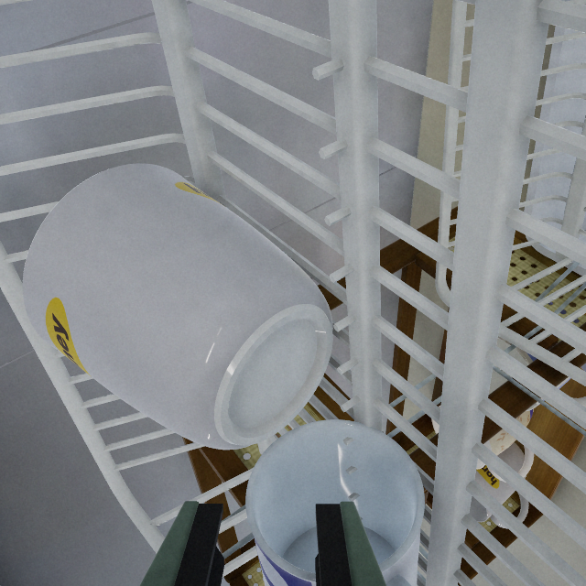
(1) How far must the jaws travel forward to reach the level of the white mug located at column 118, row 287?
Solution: Roughly 1.9cm.
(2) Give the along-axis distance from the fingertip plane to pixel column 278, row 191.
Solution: Roughly 43.1cm.
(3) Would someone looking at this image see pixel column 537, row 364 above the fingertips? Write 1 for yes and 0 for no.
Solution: 1.
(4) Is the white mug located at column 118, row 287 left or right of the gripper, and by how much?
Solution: Left 4.9cm.
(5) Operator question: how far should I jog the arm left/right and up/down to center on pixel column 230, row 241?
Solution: Left 1.3cm, up 9.0cm.
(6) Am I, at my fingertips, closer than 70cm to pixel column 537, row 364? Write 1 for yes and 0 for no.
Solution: 1
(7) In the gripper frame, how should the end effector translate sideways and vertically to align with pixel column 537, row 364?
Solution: Right 19.9cm, down 2.9cm.
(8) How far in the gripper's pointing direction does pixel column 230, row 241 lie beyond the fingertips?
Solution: Roughly 2.8cm.
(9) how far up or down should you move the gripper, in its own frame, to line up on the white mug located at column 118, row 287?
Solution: Up 7.5cm.
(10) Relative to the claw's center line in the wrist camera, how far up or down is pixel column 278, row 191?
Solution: Up 10.5cm.
